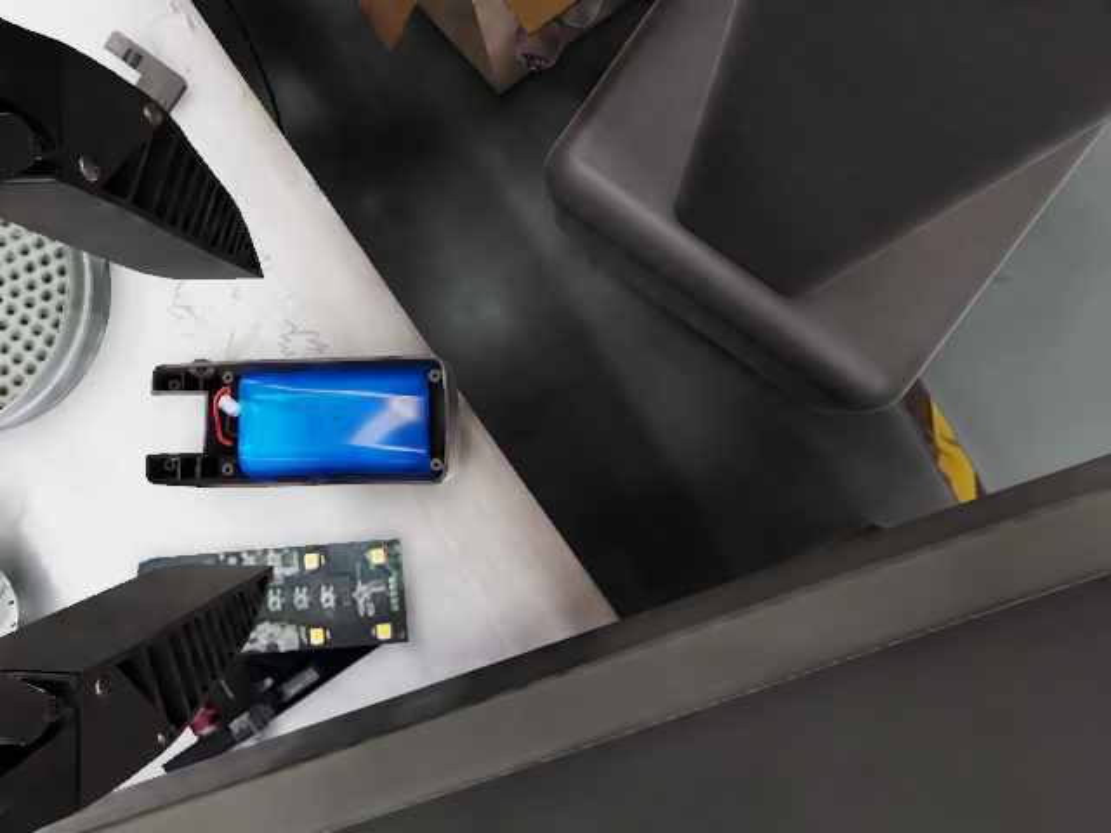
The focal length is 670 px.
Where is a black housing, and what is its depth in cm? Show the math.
Position in the image: (414, 394)
Edges: (204, 423), (460, 419)
Span in pixels = √((460 − 204)² + (423 − 419)²) = 256 px
Physical span ≈ 9.0 cm
Distance from the camera = focal length × physical span ÷ span in pixels = 670 × 9.0 ÷ 256 = 23.6 cm
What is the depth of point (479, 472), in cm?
26.3
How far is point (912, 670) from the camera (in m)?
0.17
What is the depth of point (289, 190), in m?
0.26
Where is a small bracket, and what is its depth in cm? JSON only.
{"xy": [164, 80], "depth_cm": 25.6}
